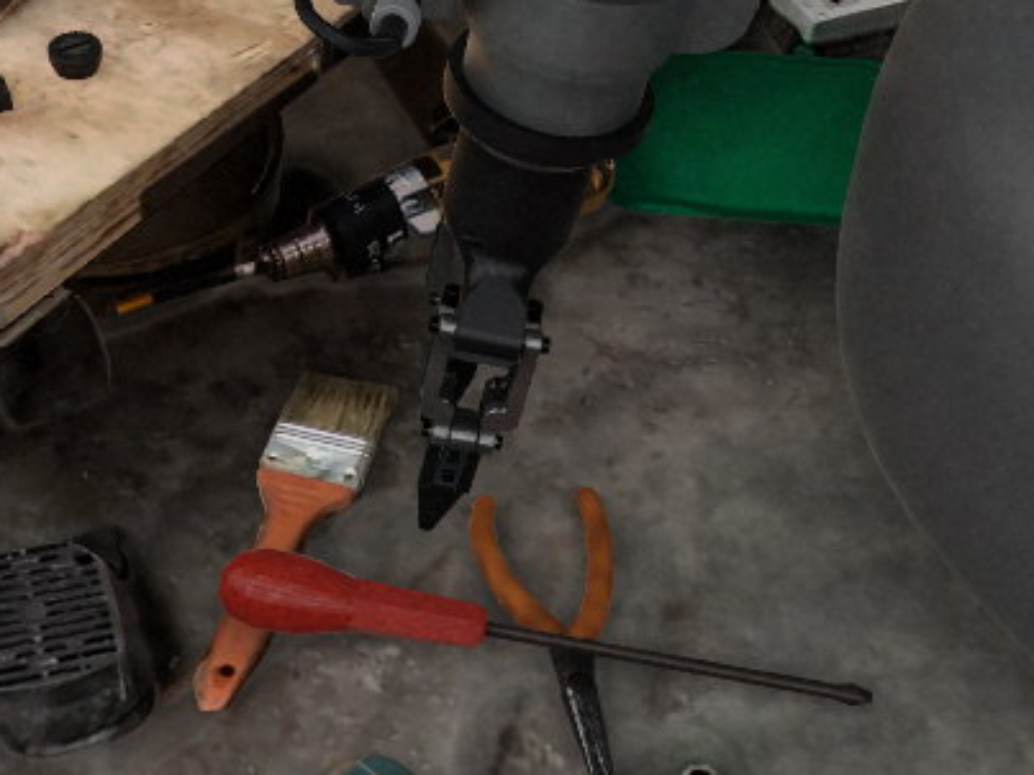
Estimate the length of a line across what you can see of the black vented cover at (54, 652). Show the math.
Real size ≈ 9.1 cm
Opposite edges: (28, 546), (79, 748)
Size in pixels = √((79 - 28)² + (748 - 546)²) = 208 px
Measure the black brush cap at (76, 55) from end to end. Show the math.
Real size ≈ 2.2 cm
Opposite edges: (49, 55), (101, 55)
Size in pixels = 101 - 49 = 52 px
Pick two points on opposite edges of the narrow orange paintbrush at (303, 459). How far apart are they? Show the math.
Real size ≈ 5.0 cm
Opposite edges: (267, 446), (366, 483)
Size in pixels = √((366 - 267)² + (483 - 446)²) = 106 px
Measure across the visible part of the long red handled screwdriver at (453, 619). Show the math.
Real size ≈ 27.5 cm
Opposite edges: (221, 581), (864, 688)
Size in pixels = √((864 - 221)² + (688 - 581)²) = 652 px
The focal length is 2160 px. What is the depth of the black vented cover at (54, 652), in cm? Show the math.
Distance from the camera = focal length × real size / size in pixels = 2160 × 9.1 / 208 = 94.5 cm
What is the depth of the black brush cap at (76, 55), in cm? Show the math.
Distance from the camera = focal length × real size / size in pixels = 2160 × 2.2 / 52 = 91.4 cm
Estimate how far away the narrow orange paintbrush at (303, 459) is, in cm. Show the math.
Distance from the camera = focal length × real size / size in pixels = 2160 × 5.0 / 106 = 101.9 cm
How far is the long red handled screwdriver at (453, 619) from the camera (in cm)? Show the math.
Distance from the camera = focal length × real size / size in pixels = 2160 × 27.5 / 652 = 91.1 cm
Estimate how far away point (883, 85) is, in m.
0.90
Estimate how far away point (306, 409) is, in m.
1.02
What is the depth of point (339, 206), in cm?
107.2
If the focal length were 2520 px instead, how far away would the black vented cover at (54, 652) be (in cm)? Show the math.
Distance from the camera = focal length × real size / size in pixels = 2520 × 9.1 / 208 = 110.2 cm
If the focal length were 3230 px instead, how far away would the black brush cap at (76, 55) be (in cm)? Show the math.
Distance from the camera = focal length × real size / size in pixels = 3230 × 2.2 / 52 = 136.7 cm
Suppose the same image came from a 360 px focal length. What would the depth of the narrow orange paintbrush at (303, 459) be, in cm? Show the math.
Distance from the camera = focal length × real size / size in pixels = 360 × 5.0 / 106 = 17.0 cm
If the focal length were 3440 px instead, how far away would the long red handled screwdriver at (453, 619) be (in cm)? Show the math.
Distance from the camera = focal length × real size / size in pixels = 3440 × 27.5 / 652 = 145.1 cm
